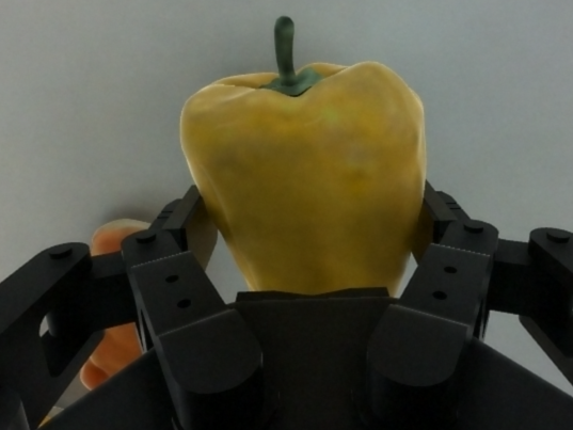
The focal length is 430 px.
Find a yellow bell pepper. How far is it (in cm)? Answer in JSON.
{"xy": [284, 208], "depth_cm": 11.6}
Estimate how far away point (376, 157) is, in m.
0.108
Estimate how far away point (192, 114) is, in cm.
11.4
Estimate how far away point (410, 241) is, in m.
0.124
